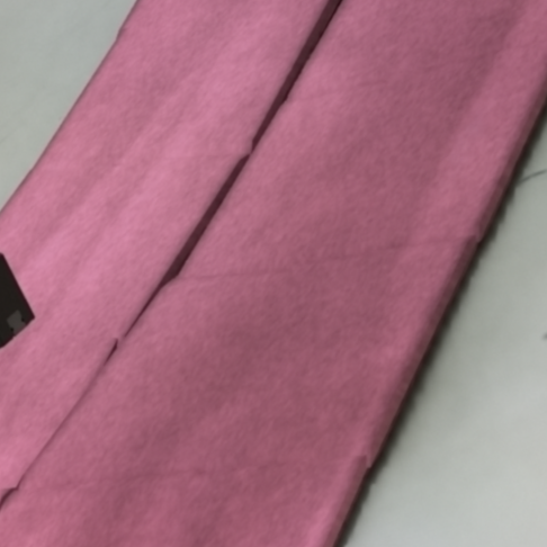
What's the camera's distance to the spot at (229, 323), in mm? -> 817 millimeters
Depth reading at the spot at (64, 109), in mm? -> 1000 millimeters
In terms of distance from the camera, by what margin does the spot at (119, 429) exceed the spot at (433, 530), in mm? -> 109 millimeters
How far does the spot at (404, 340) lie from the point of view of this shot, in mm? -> 757 millimeters
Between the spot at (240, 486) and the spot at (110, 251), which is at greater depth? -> the spot at (110, 251)
